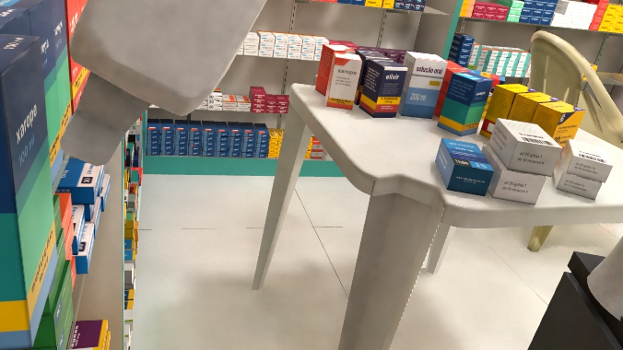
<question>Which one is deeper in the image, the blue green box @ column 474, row 96 or the blue box @ column 459, row 173? Answer in a sentence.</question>
<answer>The blue green box, it's more distant.</answer>
<question>Edge to edge, how wide is the wide white box @ column 515, row 139? Tell me briefly.</question>
<answer>The wide white box @ column 515, row 139: about 12.6 centimeters.</answer>
<question>How wide is the blue green box @ column 474, row 96, for grasping purposes? Tell me briefly.</question>
<answer>8.9 centimeters or so.</answer>
<question>Give me the range from the camera to the wide white box @ column 515, row 139. Tell me briefly.</question>
<answer>77.6 centimeters or so.</answer>
<question>The length of the blue green box @ column 474, row 96 is what? Tell me briefly.</question>
<answer>About 13.7 centimeters.</answer>
